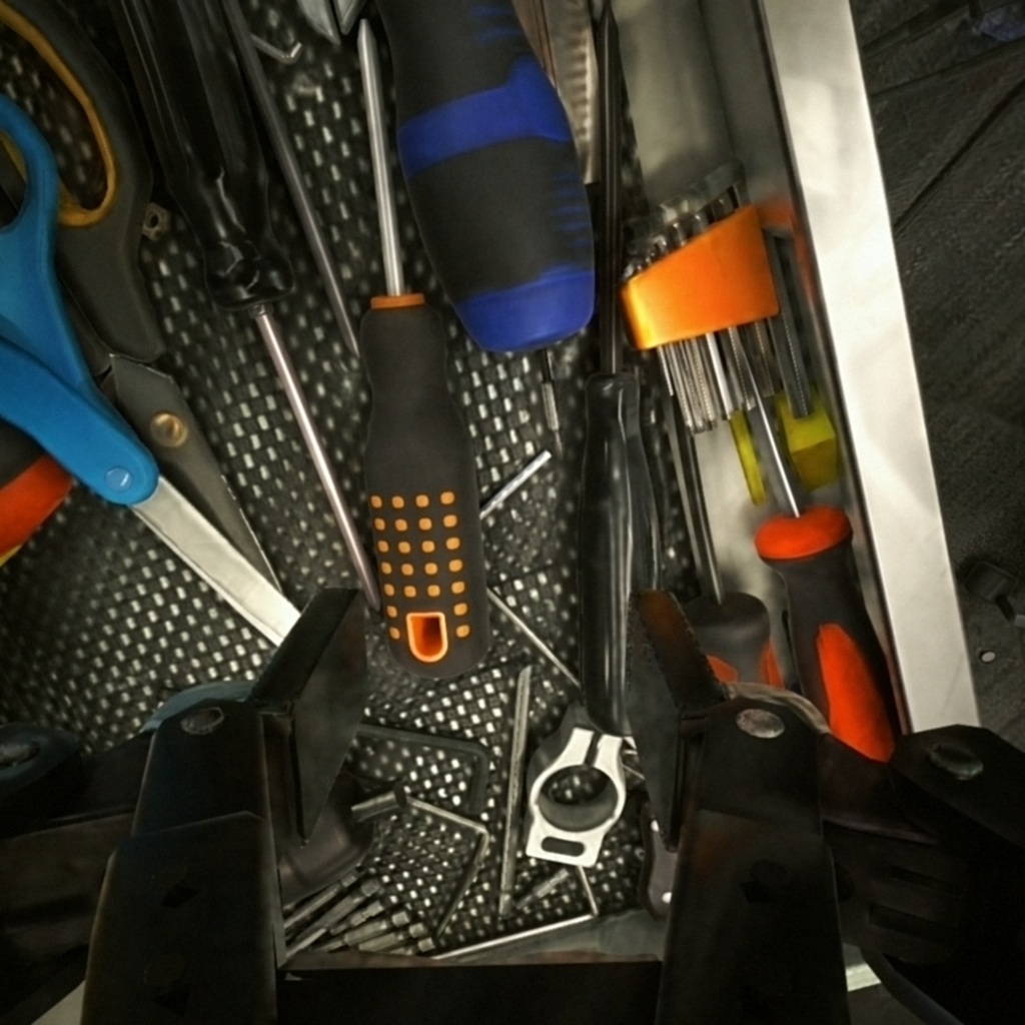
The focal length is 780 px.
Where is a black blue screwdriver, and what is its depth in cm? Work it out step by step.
Location: (520, 296)
Opposite edges: (406, 187), (575, 145)
Apparent size = √((575 − 406)² + (187 − 145)²) = 174 px
Physical size ≈ 3.9 cm
Distance from the camera = focal length × physical size ÷ apparent size = 780 × 3.9 ÷ 174 = 17.5 cm
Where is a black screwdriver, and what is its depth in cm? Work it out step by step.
Location: (426, 591)
Opposite edges: (370, 28), (442, 678)
Apparent size = √((442 − 370)² + (678 − 28)²) = 654 px
Physical size ≈ 16.1 cm
Distance from the camera = focal length × physical size ÷ apparent size = 780 × 16.1 ÷ 654 = 19.2 cm
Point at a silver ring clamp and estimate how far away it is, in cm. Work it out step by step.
Location: (574, 837)
Opposite edges: (526, 774), (625, 794)
Apparent size = √((625 − 526)² + (794 − 774)²) = 101 px
Physical size ≈ 3.2 cm
Distance from the camera = focal length × physical size ÷ apparent size = 780 × 3.2 ÷ 101 = 24.7 cm
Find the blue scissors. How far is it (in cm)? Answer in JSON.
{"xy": [60, 385], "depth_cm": 19.8}
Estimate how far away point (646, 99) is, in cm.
19.8
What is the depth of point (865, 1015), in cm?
130.5
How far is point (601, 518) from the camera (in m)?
0.210
